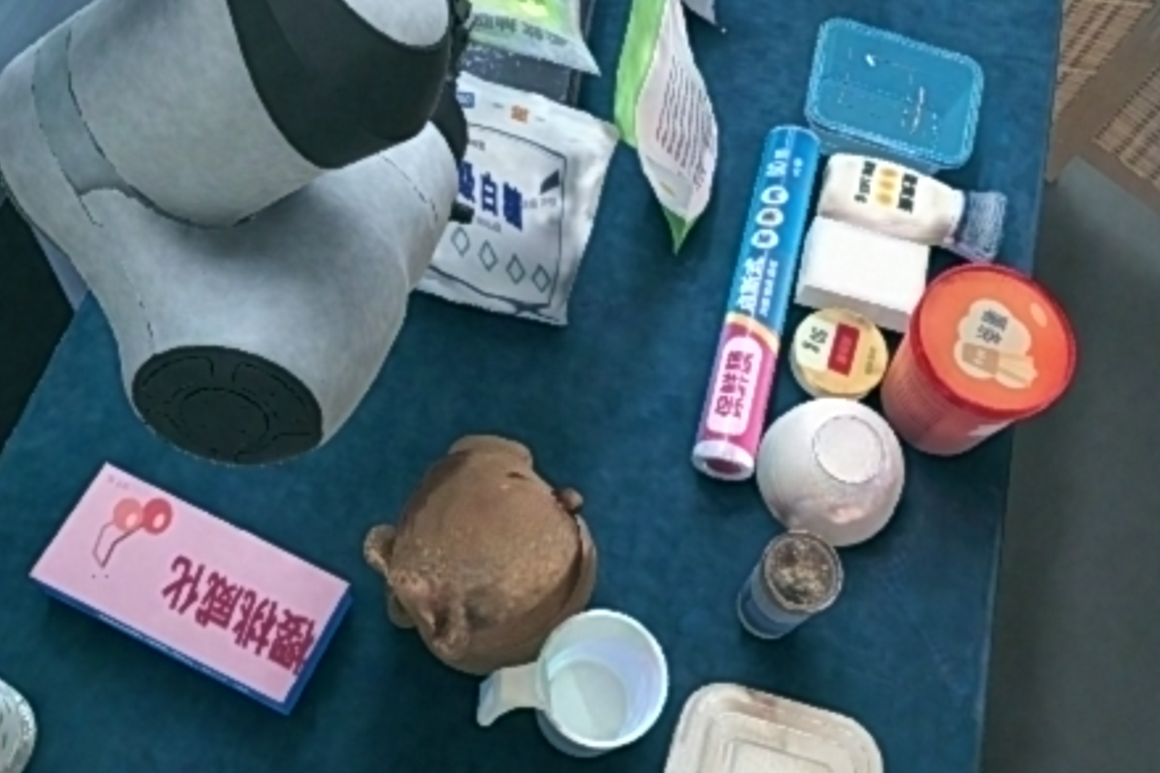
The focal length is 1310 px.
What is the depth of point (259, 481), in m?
0.914
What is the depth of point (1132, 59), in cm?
183.8
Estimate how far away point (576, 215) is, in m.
0.929
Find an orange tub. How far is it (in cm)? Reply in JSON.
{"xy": [929, 423], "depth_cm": 94.5}
